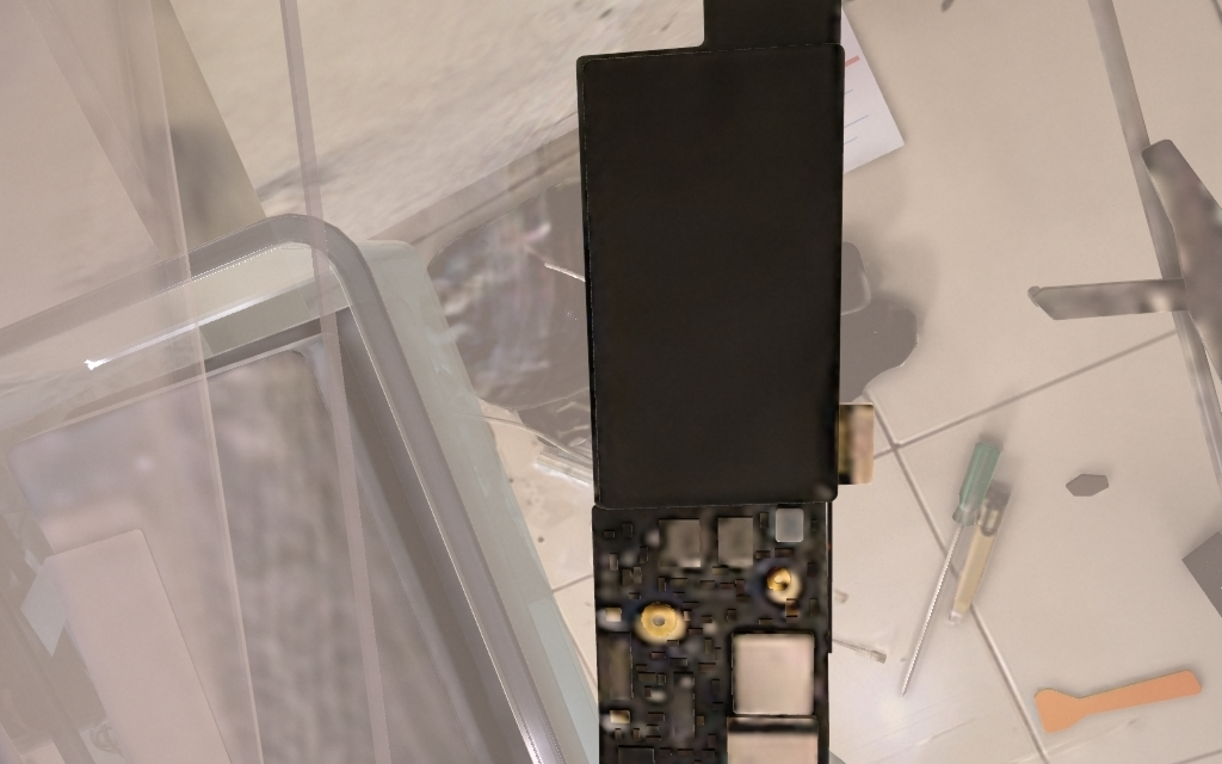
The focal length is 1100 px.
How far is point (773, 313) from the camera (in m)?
0.167
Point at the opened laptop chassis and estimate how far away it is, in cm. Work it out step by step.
Location: (739, 170)
Edges: (589, 387), (839, 379)
Size in pixels = √((839 - 589)² + (387 - 379)²) = 250 px
Real size ≈ 3.8 cm
Distance = focal length × real size / size in pixels = 1100 × 3.8 / 250 = 16.7 cm
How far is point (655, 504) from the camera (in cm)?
17.5
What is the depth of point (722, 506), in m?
0.177
